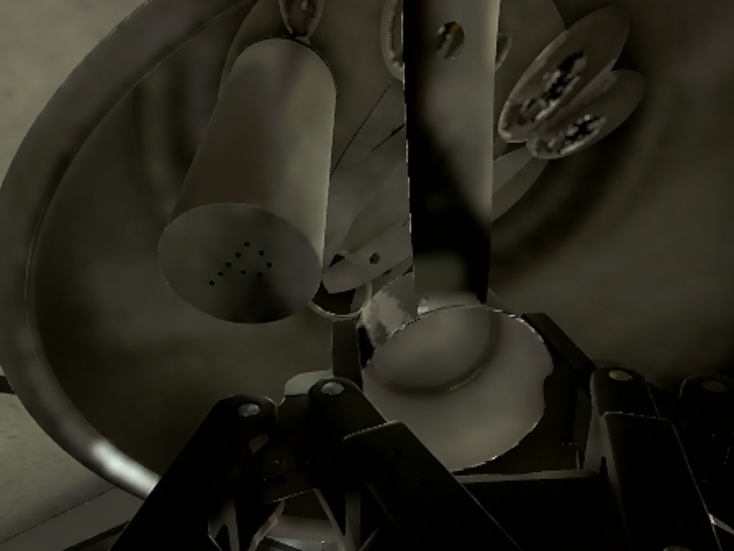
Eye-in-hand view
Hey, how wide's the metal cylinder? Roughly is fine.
3cm
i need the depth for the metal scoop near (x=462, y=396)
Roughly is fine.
18cm
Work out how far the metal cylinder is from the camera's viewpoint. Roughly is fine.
10cm
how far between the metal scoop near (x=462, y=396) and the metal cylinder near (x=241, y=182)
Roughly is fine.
11cm
